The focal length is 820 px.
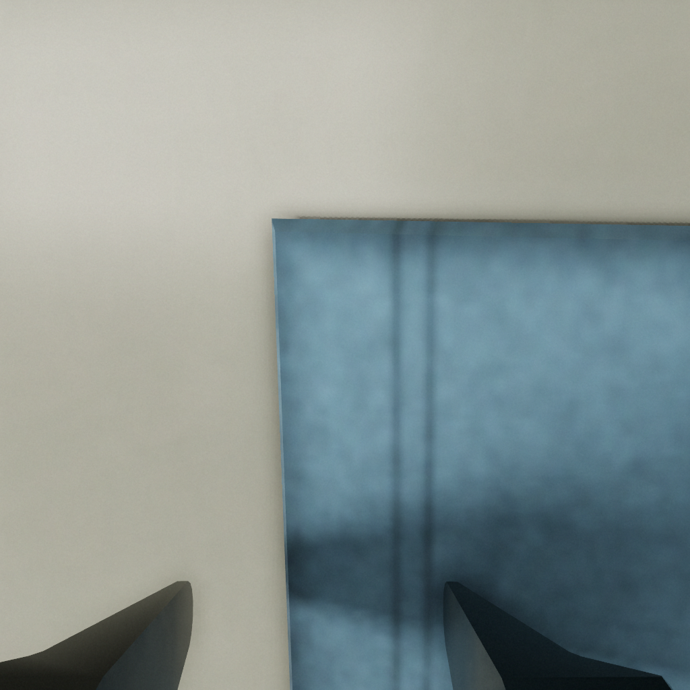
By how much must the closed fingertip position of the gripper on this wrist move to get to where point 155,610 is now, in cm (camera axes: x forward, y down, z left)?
(-1.6, -0.4, 1.5)

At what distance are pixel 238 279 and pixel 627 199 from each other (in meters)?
0.04

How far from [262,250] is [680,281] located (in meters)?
0.05

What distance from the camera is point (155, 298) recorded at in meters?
0.10

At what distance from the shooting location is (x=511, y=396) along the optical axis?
0.288ft

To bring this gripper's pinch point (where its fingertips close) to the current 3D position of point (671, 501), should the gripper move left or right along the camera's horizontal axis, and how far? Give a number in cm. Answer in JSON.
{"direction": "right", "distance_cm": 3.7}

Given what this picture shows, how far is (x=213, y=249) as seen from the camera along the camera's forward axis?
10.0 cm

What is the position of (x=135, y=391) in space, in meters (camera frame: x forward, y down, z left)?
(0.108, 0.006, 0.028)

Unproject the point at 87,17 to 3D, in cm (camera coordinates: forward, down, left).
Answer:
(9.7, -3.9, 3.0)

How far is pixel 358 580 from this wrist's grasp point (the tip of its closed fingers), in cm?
0.6

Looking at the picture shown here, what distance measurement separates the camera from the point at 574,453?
8.7cm

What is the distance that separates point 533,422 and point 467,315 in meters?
0.01

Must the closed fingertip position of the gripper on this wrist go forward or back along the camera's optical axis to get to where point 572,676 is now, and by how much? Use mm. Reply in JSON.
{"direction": "back", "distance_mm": 35}

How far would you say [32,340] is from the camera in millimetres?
112

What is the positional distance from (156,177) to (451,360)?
42mm

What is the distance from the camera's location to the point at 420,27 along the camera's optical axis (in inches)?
3.39

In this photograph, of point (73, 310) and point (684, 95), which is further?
point (73, 310)

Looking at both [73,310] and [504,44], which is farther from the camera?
[73,310]

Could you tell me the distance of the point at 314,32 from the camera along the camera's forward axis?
9.0 cm

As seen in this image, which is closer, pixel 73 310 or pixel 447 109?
pixel 447 109

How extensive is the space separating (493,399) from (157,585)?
5.8 cm

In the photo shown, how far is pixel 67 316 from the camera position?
0.11 metres

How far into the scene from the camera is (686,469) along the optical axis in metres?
0.08

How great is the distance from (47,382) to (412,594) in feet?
0.18

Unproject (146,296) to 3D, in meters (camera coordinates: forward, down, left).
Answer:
(0.104, -0.006, 0.025)
